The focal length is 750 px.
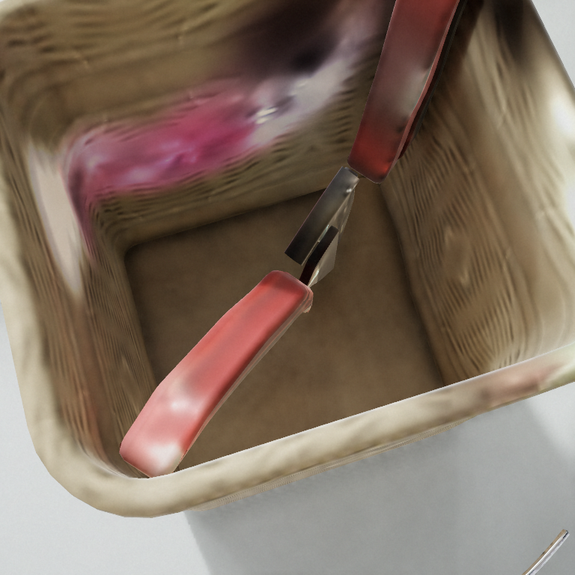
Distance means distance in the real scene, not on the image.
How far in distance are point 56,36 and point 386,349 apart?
6.88 inches

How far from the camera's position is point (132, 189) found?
0.26 meters

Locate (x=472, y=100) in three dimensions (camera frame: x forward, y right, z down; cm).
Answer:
(20.3, 5.0, -5.1)

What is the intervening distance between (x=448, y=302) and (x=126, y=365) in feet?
0.37

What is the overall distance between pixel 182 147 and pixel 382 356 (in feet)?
0.38

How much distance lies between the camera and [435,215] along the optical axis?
25.7 cm

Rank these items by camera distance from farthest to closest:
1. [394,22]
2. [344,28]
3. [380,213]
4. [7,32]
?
[380,213] → [344,28] → [394,22] → [7,32]

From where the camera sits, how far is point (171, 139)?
0.24 m

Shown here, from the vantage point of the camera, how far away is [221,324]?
0.614 ft

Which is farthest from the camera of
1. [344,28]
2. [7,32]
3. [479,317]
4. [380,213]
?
[380,213]

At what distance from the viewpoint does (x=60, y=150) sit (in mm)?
216

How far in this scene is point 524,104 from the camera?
0.575 feet

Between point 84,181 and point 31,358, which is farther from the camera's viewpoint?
point 84,181

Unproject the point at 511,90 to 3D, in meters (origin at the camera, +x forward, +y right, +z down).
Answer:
(0.179, 0.054, -0.047)

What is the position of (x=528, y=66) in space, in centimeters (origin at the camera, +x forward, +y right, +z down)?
(16.8, 5.4, -5.0)

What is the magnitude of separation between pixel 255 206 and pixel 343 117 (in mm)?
64

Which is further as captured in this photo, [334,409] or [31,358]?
[334,409]

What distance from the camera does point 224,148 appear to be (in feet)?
0.84

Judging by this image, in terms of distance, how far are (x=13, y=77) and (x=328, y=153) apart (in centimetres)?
13.7

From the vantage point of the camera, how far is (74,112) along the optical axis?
0.688 feet

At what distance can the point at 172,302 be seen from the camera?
0.30m

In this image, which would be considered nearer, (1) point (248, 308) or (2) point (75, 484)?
(2) point (75, 484)

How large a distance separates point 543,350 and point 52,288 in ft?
0.39
